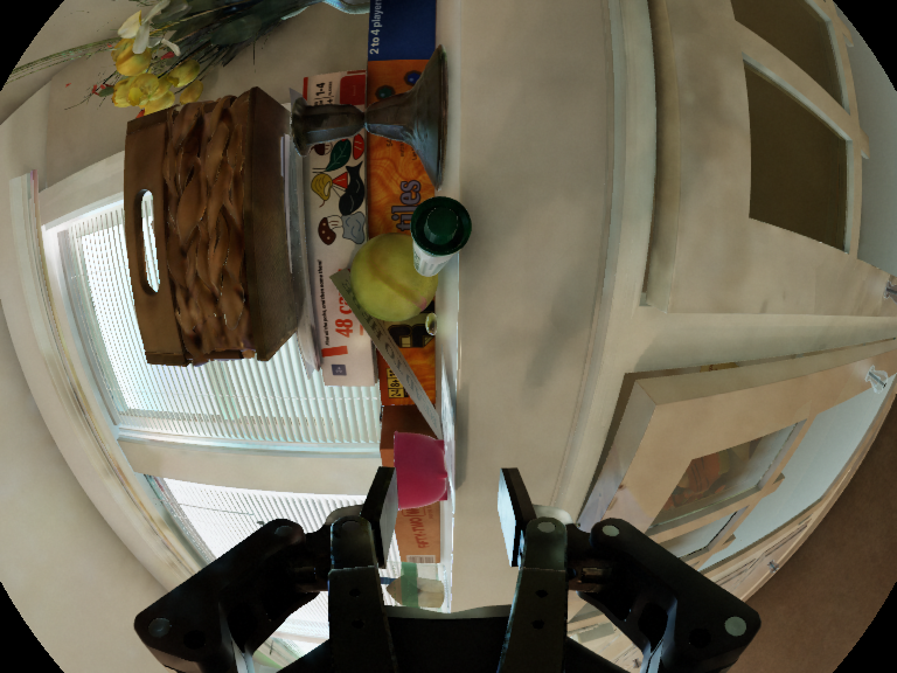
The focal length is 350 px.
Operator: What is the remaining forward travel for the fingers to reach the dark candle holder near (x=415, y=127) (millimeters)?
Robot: About 61 mm.
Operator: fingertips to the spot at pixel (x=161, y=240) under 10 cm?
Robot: No.
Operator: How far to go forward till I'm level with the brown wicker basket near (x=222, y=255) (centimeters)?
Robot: About 7.0 cm.
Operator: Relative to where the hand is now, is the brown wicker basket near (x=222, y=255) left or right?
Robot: Left.
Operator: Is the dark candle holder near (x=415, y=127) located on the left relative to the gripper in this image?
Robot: Yes.
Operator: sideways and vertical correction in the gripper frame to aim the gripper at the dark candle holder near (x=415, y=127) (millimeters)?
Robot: 19 mm left, 172 mm up.
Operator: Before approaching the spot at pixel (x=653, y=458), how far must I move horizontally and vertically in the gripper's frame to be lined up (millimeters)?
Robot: 129 mm right, 22 mm down.
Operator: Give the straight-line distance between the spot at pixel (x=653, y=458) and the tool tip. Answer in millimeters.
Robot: About 140 mm.
